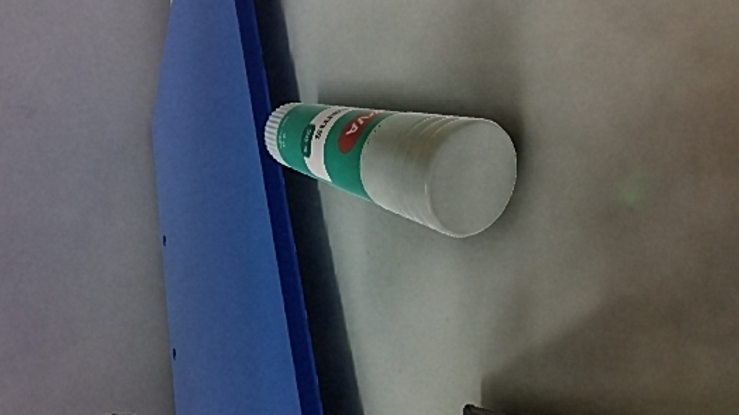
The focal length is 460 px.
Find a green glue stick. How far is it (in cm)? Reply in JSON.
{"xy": [334, 134], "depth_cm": 10.0}
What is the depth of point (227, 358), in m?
0.194
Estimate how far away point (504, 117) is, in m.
0.083
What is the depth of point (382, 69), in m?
0.117
